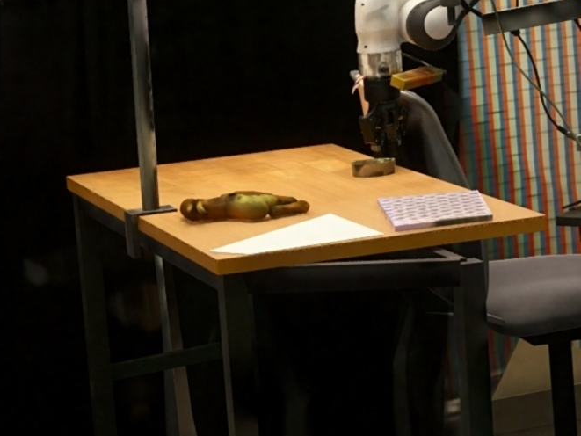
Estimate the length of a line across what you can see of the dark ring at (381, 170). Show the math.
Actual size ~ 8.6 cm
Opposite edges: (351, 167), (394, 167)
Size in the image = 394 - 351 = 43 px
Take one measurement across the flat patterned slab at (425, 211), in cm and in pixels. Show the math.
Actual size ~ 18.4 cm
Opposite edges: (385, 215), (487, 206)
Size in the image = sqrt((487 - 385)**2 + (215 - 206)**2) = 102 px
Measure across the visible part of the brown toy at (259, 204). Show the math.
Actual size ~ 24.2 cm
Opposite edges: (180, 207), (308, 203)
Size in the image = sqrt((308 - 180)**2 + (207 - 203)**2) = 128 px
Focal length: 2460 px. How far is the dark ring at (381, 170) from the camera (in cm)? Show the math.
Depth = focal length * actual size / size in the image = 2460 * 8.6 / 43 = 492.0 cm
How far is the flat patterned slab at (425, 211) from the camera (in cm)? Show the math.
Depth = focal length * actual size / size in the image = 2460 * 18.4 / 102 = 443.8 cm
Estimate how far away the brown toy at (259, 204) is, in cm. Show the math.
Depth = focal length * actual size / size in the image = 2460 * 24.2 / 128 = 465.1 cm
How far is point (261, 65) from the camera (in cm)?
564.0
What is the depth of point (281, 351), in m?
5.742
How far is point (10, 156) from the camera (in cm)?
536.5
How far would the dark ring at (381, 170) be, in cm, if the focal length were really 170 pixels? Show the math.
Depth = focal length * actual size / size in the image = 170 * 8.6 / 43 = 34.0 cm
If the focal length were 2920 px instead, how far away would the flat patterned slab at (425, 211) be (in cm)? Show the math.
Depth = focal length * actual size / size in the image = 2920 * 18.4 / 102 = 526.7 cm
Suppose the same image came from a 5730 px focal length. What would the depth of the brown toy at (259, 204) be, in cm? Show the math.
Depth = focal length * actual size / size in the image = 5730 * 24.2 / 128 = 1083.3 cm
